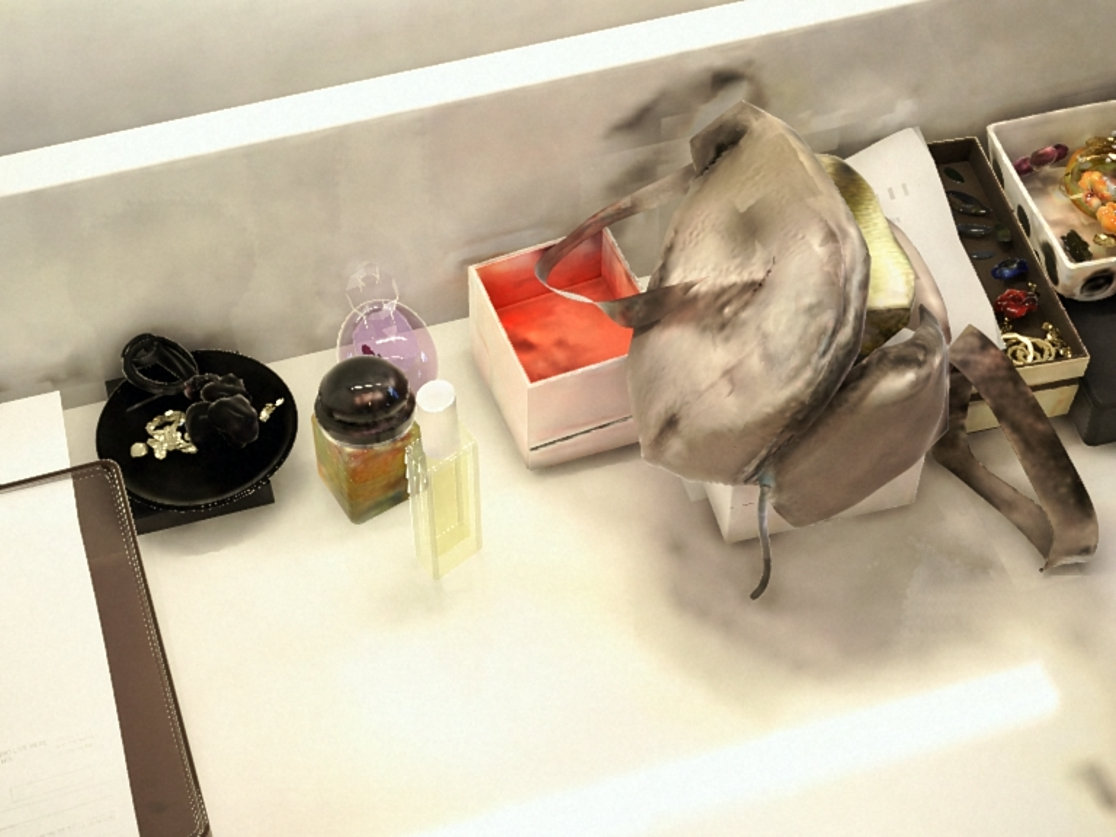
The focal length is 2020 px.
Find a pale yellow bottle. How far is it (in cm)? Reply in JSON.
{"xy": [454, 541], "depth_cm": 94.2}
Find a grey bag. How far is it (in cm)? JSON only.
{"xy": [795, 397], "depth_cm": 85.0}
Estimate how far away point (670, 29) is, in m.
0.969
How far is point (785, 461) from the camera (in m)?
0.876
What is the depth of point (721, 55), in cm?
97.0
